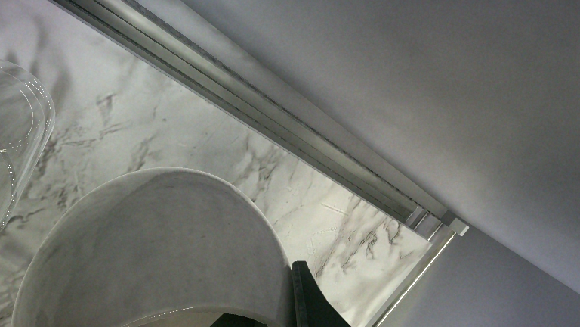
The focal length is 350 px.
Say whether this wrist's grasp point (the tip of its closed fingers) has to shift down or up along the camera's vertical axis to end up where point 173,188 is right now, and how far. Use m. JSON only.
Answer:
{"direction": "up", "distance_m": 0.045}

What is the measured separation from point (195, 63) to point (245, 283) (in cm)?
18.2

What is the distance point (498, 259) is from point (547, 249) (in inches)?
8.21

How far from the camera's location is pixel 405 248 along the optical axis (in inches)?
14.49

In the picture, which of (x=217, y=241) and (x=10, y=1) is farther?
(x=10, y=1)

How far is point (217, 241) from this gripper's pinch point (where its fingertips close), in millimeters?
55

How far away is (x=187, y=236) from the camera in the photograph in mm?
108

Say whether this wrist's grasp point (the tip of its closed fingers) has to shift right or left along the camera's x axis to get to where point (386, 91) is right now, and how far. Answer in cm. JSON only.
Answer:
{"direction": "right", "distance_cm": 3.0}

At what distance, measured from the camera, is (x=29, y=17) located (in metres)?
0.192

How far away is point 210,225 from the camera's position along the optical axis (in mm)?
115

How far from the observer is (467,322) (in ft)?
1.185

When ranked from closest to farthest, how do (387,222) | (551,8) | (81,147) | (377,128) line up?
(551,8)
(377,128)
(81,147)
(387,222)

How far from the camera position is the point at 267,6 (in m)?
0.102

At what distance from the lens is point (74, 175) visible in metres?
0.232

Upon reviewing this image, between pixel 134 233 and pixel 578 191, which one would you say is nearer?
pixel 578 191

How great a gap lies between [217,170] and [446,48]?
0.226 meters

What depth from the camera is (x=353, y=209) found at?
0.323 metres

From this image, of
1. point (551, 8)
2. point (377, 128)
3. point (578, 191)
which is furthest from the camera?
point (377, 128)

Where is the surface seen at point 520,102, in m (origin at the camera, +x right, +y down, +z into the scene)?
(0.035, -0.009, 0.054)

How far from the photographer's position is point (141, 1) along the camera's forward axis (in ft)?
0.803

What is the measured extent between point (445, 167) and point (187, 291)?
0.396 ft

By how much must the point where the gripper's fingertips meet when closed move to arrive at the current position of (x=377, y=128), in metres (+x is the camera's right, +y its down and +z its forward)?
(0.049, -0.073, 0.035)

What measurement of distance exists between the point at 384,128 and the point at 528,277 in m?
0.279

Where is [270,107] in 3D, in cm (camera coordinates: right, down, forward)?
(-1.5, -4.4, 27.5)

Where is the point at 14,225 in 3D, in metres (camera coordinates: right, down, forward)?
(-0.182, 0.041, 0.231)

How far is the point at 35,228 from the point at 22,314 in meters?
0.164

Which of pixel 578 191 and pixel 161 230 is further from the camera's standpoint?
pixel 161 230
